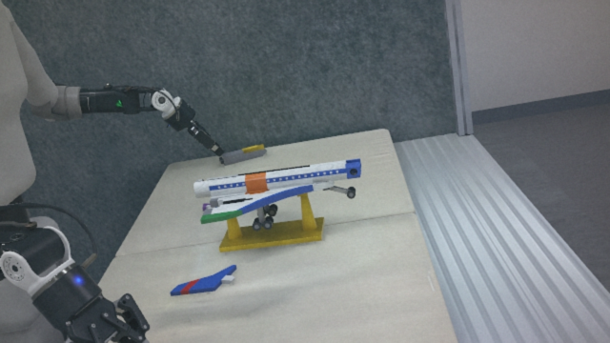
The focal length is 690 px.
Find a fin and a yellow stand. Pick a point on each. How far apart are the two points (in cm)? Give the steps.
Fin: at (216, 281), depth ≈ 119.7 cm
Yellow stand: at (247, 236), depth ≈ 134.8 cm
Offset in the image plane ≈ 7.6 cm
Depth offset = 134.8 − 119.7 = 15.1 cm
Distance = √(offset in the image plane² + depth offset²) = √(7.6² + 15.1²) = 16.9 cm
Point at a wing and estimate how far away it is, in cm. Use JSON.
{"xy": [226, 208], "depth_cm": 125.2}
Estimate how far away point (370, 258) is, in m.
1.198
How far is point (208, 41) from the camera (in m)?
1.871
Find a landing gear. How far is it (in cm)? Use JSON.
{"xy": [259, 220], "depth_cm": 130.5}
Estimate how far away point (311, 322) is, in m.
1.035
